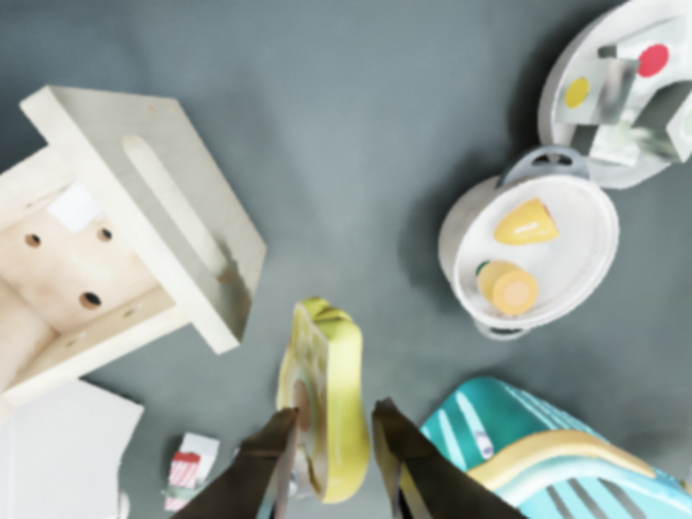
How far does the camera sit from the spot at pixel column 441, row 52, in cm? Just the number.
25.1
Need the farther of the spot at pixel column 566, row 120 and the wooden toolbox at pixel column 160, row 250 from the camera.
spot at pixel column 566, row 120
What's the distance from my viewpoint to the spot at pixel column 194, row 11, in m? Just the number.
0.220
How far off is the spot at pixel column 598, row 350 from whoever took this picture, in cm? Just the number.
37.8
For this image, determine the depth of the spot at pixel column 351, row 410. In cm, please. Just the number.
10.0
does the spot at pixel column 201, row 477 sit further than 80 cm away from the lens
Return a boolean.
False
